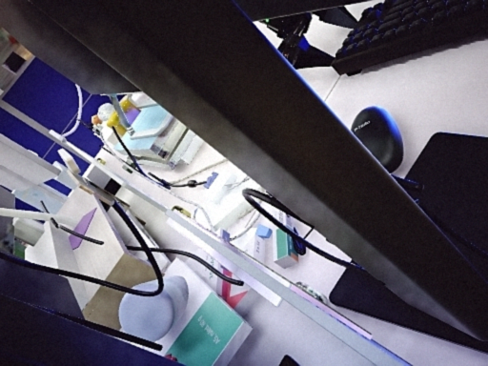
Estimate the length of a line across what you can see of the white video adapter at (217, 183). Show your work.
True span ≈ 5.6 cm
Endpoints: (207, 198), (227, 170)
Span in pixels = √((227 − 207)² + (198 − 170)²) = 34 px
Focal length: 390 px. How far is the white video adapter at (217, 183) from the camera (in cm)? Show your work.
Distance from the camera = focal length × true span / span in pixels = 390 × 5.6 / 34 = 64.2 cm
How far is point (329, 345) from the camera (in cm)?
37.3
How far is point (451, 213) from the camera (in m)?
0.347
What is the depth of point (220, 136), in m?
0.175
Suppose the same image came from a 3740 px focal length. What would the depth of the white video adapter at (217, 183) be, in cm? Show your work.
Distance from the camera = focal length × true span / span in pixels = 3740 × 5.6 / 34 = 616.0 cm
